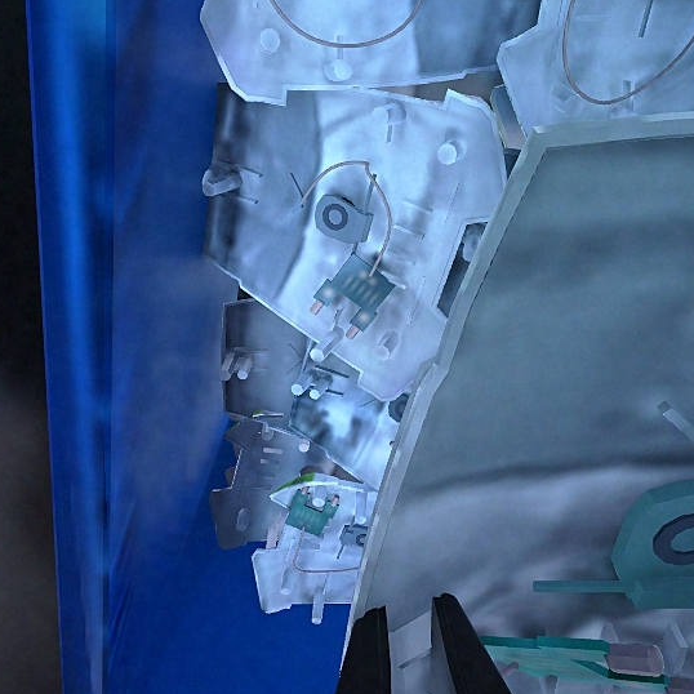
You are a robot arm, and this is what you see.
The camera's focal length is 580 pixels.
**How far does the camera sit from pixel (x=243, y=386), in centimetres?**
Approximately 30.5 centimetres

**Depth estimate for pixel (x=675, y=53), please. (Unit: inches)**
Approximately 7.2 inches

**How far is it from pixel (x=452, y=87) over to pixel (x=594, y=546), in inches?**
Approximately 7.4 inches

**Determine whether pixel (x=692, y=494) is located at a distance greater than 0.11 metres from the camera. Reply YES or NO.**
NO

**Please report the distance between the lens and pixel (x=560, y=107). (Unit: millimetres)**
Approximately 176 millimetres

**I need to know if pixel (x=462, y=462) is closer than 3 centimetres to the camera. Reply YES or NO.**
NO

